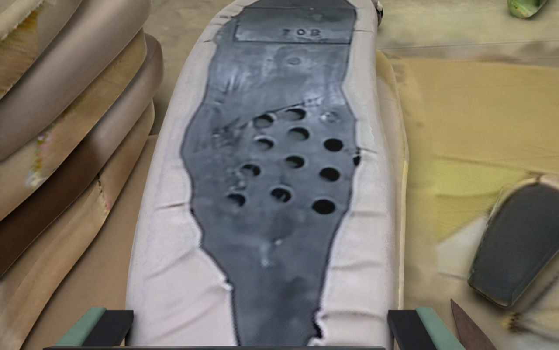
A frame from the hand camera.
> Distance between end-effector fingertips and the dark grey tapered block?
12.6 cm
